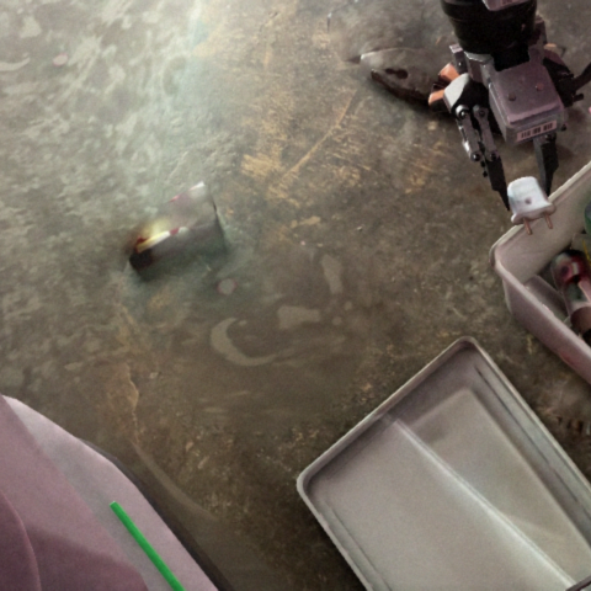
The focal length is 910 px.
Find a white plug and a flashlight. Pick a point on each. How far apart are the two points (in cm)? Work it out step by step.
White plug: pixel (528, 209), depth ≈ 74.0 cm
Flashlight: pixel (573, 285), depth ≈ 79.5 cm
Gap in the image plane ≈ 7.7 cm
Depth gap = 79.5 − 74.0 = 5.5 cm
Straight-line distance = √(gap in the image plane² + depth gap²) = √(7.7² + 5.5²) = 9.5 cm
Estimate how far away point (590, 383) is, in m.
0.797
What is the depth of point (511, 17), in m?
0.612
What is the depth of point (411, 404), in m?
0.819
